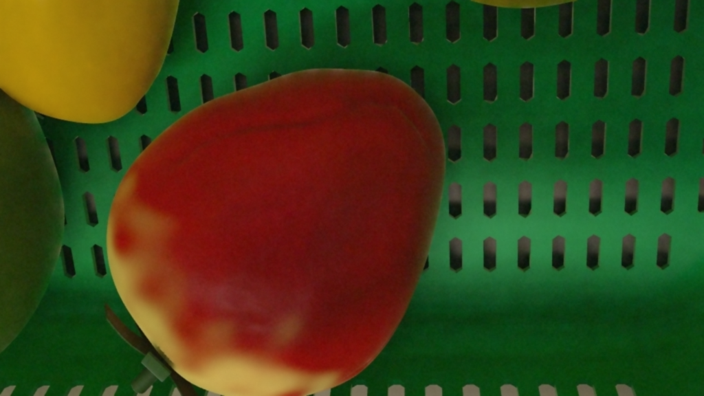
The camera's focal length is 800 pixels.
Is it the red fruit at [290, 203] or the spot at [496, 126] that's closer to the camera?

the red fruit at [290, 203]

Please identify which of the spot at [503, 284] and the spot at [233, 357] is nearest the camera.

the spot at [233, 357]

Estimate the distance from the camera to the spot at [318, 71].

13.4 centimeters

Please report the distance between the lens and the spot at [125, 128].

16.4 centimeters

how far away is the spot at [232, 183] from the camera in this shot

11.9 centimeters

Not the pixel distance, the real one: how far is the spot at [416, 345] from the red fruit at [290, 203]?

6.3 centimeters

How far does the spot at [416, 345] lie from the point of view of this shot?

17.0 centimeters

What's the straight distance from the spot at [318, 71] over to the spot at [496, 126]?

4.2 centimeters

